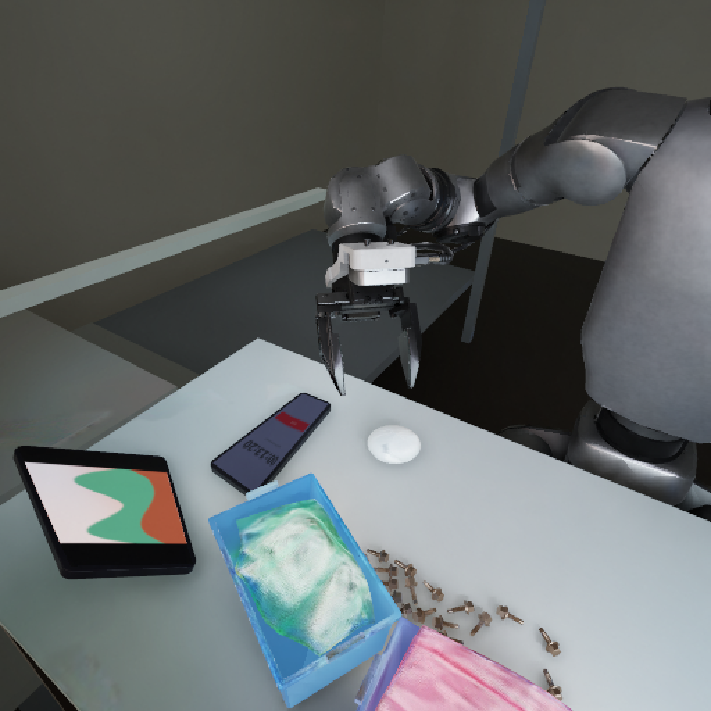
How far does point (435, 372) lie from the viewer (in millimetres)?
1932

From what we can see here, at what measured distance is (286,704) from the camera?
0.310 m

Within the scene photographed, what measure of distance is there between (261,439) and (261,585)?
0.653 ft

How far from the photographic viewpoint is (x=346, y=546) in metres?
0.360

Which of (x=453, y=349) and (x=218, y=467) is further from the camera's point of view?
(x=453, y=349)

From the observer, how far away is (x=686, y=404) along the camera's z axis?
17.55 inches

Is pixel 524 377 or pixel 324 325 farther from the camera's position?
pixel 524 377

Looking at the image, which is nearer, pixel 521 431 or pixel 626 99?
pixel 626 99

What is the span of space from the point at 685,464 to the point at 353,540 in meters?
0.414

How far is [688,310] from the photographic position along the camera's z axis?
37.9 centimetres

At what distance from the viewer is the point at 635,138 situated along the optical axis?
355mm

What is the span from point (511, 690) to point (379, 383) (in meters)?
1.576

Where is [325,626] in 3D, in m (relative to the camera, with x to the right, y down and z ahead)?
(-0.020, 0.178, 0.304)

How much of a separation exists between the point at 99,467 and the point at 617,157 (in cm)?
52.2

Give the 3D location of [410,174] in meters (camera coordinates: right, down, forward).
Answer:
(0.051, -0.168, 0.430)

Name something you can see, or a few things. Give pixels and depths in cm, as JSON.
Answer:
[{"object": "black touchscreen gadget", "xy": [96, 504], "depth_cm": 39.5}, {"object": "phone", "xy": [261, 443], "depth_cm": 50.7}, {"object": "green plastic bag", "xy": [289, 596], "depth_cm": 32.4}]

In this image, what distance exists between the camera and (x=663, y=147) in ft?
1.149

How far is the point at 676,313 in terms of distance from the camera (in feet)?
1.270
